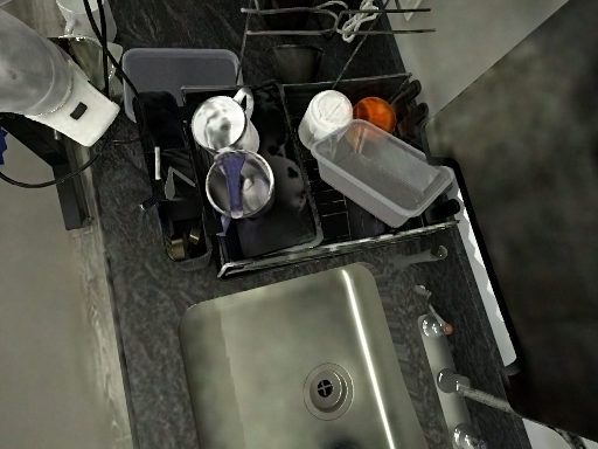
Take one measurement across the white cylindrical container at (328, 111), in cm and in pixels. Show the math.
Actual size ≈ 10.8 cm
Opposite edges: (297, 132), (347, 99)
Size in the image = √((347 - 297)² + (132 - 99)²) = 60 px
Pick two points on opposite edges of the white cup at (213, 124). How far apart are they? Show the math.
Actual size ≈ 8.3 cm
Opposite edges: (191, 128), (249, 120)
Size in the image = √((249 - 191)² + (128 - 120)²) = 59 px
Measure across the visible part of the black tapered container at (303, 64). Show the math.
Actual size ≈ 9.7 cm
Opposite edges: (272, 64), (321, 64)
Size in the image = 321 - 272 = 49 px
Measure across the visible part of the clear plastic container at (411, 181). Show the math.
Actual size ≈ 18.9 cm
Opposite edges: (328, 134), (429, 203)
Size in the image = √((429 - 328)² + (203 - 134)²) = 122 px
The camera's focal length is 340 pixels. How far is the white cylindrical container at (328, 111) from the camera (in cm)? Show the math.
Depth = focal length · actual size / size in the image = 340 · 10.8 / 60 = 61.2 cm
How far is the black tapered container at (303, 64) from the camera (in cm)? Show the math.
Depth = focal length · actual size / size in the image = 340 · 9.7 / 49 = 67.3 cm
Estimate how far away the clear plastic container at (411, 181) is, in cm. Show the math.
Depth = focal length · actual size / size in the image = 340 · 18.9 / 122 = 52.7 cm
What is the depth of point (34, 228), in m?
1.328
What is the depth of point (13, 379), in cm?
120.9
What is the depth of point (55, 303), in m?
1.290
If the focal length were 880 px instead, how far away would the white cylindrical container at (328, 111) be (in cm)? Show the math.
Depth = focal length · actual size / size in the image = 880 · 10.8 / 60 = 158.4 cm
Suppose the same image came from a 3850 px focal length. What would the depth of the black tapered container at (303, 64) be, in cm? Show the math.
Depth = focal length · actual size / size in the image = 3850 · 9.7 / 49 = 762.1 cm
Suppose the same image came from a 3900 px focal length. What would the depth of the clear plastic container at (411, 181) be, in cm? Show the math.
Depth = focal length · actual size / size in the image = 3900 · 18.9 / 122 = 604.2 cm
